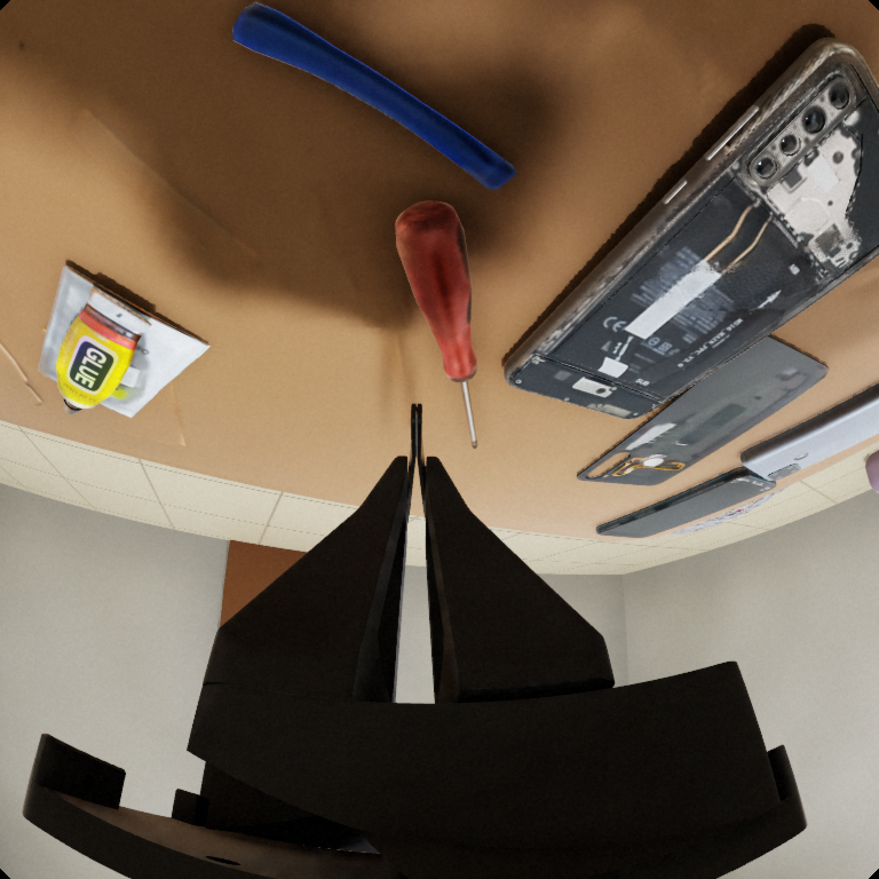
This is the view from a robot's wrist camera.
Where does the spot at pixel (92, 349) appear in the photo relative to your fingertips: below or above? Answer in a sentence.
The spot at pixel (92, 349) appears above the fingertips in the photo.

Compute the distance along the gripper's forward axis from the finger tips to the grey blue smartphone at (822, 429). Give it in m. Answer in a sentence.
The along-axis distance from the fingertips to the grey blue smartphone at (822, 429) works out to 0.052 meters.

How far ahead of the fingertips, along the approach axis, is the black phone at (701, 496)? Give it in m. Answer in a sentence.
The forward distance from the fingertips along the gripper's pointing direction to the black phone at (701, 496) is 0.103 meters.

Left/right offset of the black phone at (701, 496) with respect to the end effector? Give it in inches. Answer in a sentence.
The side offset from the fingertips to the black phone at (701, 496) works out to 8.3 inches right.

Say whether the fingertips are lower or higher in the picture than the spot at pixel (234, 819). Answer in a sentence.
The fingertips are higher in the picture.

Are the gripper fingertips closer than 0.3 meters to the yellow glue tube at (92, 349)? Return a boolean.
True

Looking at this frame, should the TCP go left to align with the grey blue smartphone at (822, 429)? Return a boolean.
False

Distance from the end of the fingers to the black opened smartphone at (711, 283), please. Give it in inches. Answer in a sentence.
The distance separating the black opened smartphone at (711, 283) from the fingertips is 4.1 inches.

